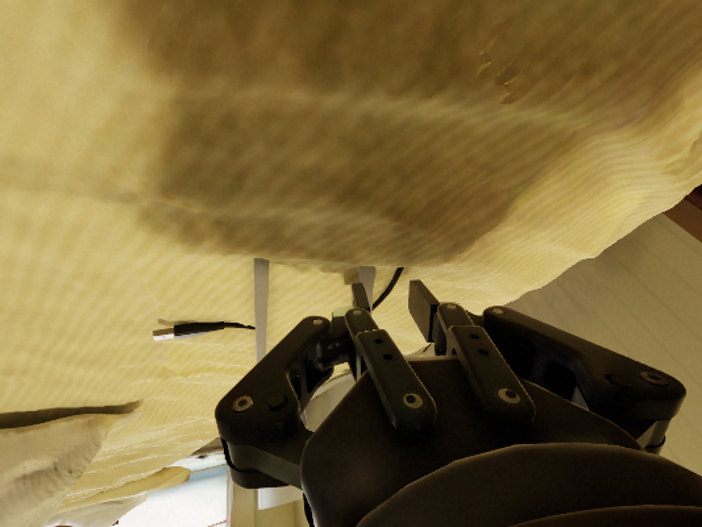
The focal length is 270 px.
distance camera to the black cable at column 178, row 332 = 0.179 m.
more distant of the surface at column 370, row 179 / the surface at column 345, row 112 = The surface at column 370, row 179.
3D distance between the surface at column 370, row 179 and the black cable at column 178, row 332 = 0.165 m.
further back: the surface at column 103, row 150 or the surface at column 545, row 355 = The surface at column 545, row 355.
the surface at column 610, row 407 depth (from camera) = 0.082 m.
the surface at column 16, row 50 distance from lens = 0.064 m.
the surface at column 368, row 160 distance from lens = 0.103 m.
